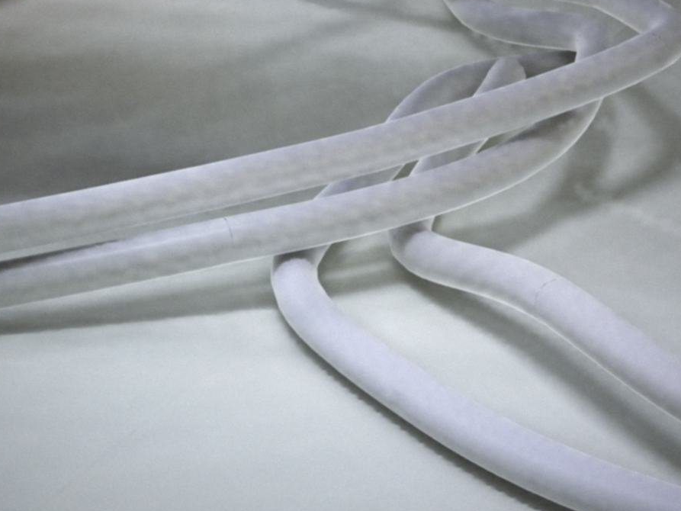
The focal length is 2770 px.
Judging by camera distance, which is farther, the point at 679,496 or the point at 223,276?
the point at 223,276

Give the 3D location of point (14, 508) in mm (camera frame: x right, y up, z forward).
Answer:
(-44, -35, 379)

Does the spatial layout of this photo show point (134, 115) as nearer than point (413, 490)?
No

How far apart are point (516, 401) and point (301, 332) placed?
3.7cm

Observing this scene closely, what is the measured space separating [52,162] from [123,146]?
1.6cm

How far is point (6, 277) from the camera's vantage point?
437 millimetres

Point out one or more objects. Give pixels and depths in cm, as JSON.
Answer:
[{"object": "white cables", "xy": [573, 90], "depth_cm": 48.0}]

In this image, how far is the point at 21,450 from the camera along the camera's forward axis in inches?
15.63

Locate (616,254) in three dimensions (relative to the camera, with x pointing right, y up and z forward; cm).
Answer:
(4.7, 0.0, 47.3)

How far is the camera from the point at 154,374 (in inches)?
16.68

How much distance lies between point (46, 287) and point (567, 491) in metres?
0.11

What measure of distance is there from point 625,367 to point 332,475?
0.143 ft

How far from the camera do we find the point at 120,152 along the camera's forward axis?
529mm

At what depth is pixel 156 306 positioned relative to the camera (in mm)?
451

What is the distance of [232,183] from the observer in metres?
0.45

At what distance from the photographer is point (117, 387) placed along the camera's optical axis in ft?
1.37

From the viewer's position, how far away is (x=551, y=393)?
415mm
